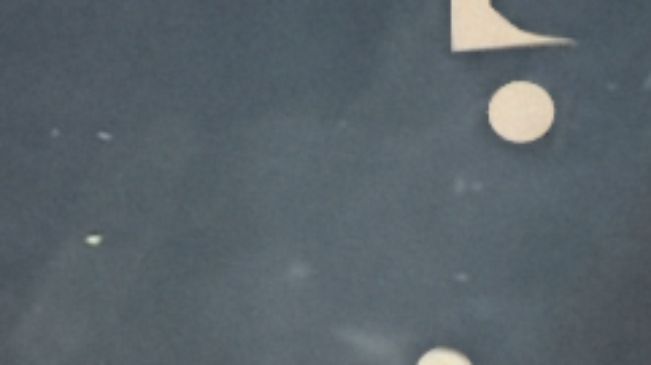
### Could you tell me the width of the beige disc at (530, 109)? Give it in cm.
1.7

